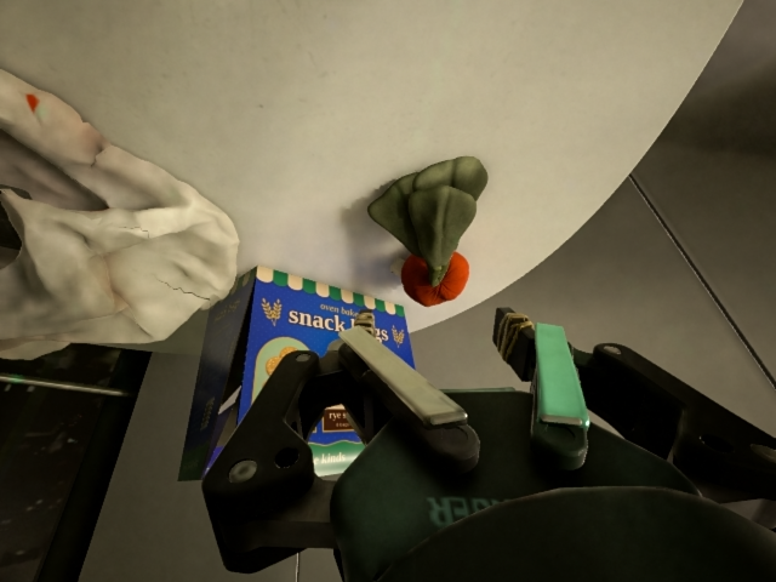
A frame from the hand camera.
Input: Tell me how far the end effector's fingertips are from the white bag near (x=93, y=229). Report lengths in millimetres. Return JSON.
Output: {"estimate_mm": 267}
Input: What is the separation between the fingertips and the green plush toy near (x=415, y=217)? Report lengths in millimetres. Return JSON.
Output: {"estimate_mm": 130}
Input: fingers -> point (x=320, y=432): lateral, vertical, depth? Report lengths in millimetres. Return JSON. Use signs: + is right and down and forward.
Output: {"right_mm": -92, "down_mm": 172, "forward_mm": 92}
